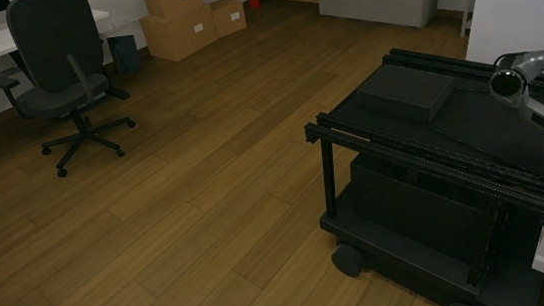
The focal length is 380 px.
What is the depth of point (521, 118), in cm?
84.3
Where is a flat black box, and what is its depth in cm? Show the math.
Location: (402, 96)
Endpoints: (362, 85), (444, 102)
Size in pixels = √((444 − 362)² + (102 − 85)²) = 84 px
Actual size ≈ 28.5 cm
Distance = focal length × actual size / size in pixels = 380 × 28.5 / 84 = 128.9 cm
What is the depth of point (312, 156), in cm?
235.2
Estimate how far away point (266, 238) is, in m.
1.872
